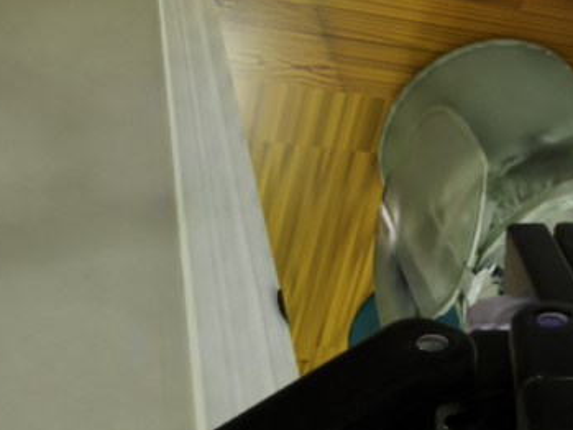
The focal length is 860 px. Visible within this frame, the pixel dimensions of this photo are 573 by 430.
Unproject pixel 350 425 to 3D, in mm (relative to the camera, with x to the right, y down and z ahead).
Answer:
(8, 25, 101)

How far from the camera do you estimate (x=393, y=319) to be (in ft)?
4.876

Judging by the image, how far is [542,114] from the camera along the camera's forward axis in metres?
1.389

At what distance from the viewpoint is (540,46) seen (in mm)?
1572

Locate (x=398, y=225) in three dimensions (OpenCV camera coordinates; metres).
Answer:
(0.200, 0.019, 1.516)

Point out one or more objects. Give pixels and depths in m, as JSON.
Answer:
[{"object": "round grey bin", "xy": [457, 145], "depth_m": 1.346}]

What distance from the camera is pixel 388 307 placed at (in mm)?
1516

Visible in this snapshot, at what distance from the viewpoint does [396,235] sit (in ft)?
4.972

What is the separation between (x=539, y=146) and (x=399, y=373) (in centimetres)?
126.5

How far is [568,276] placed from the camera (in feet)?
0.452

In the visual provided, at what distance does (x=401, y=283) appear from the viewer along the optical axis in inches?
57.52

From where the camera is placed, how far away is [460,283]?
4.109 feet
